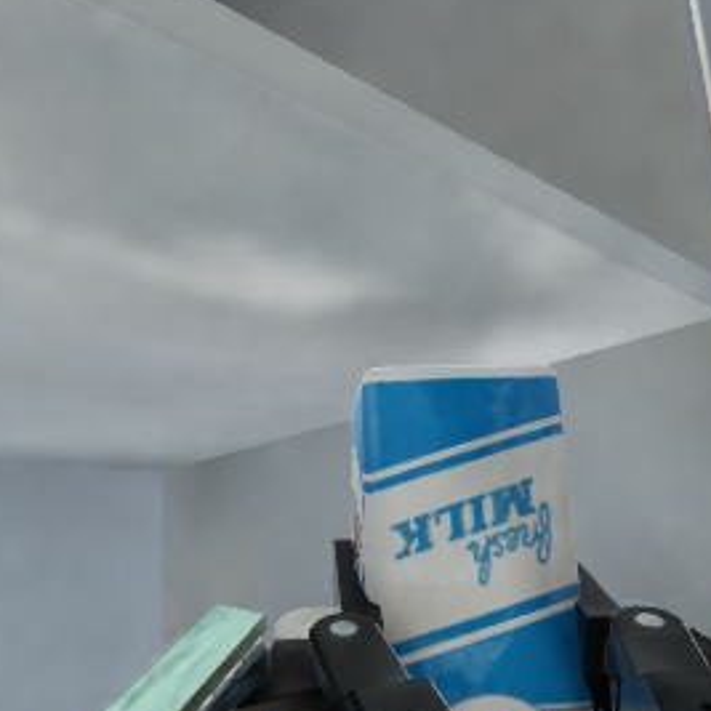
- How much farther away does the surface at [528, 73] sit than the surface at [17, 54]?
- 15.4 centimetres
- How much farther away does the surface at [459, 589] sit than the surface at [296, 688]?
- 2.1 centimetres
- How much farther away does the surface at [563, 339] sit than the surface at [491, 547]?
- 5.7 centimetres
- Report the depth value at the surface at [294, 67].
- 9.6 centimetres
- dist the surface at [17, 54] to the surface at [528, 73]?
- 18.5 centimetres
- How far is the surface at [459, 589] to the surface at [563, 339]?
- 8.2 centimetres
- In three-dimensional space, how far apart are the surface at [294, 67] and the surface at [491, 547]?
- 8.6 centimetres
